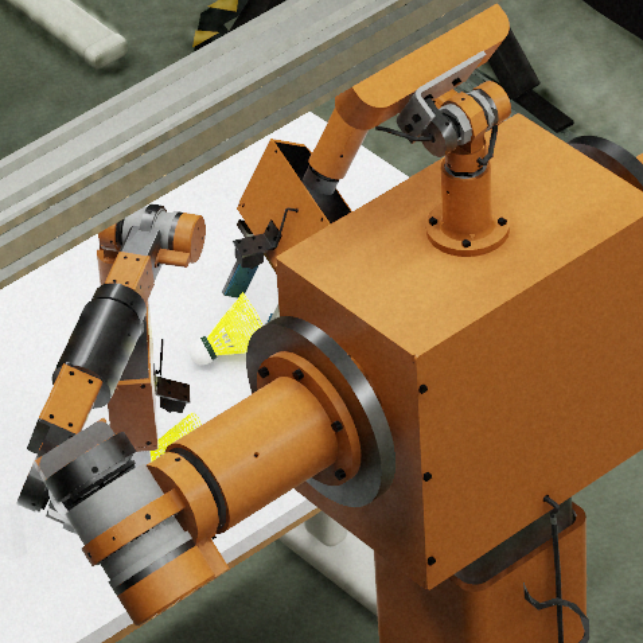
Camera distance of the yellow shuttlecock seen at x=205, y=353? I need it in feet. Digits only.

12.8

How much farther from the camera is pixel x=166, y=15 than pixel x=611, y=211? I need it in feet. Digits only.

7.5

Please identify which of pixel x=429, y=327 and pixel x=370, y=553 is nearest the camera.

pixel x=429, y=327

I want to know how far pixel x=509, y=424 is from the camera. I need it in feet. Digits only.

10.3

